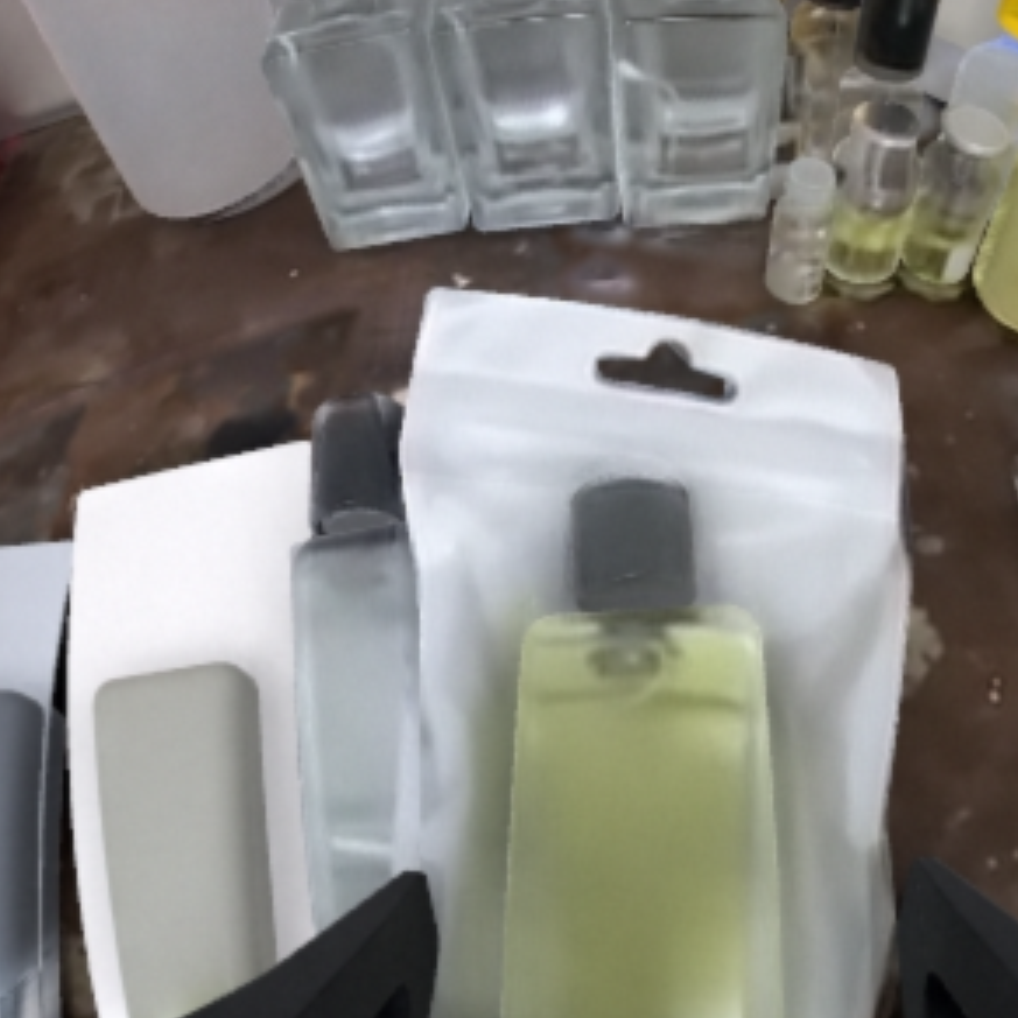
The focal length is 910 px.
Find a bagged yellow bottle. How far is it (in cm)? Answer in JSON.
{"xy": [697, 827], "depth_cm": 11.3}
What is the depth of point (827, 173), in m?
0.165
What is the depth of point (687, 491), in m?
0.139
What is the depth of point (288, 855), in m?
0.149
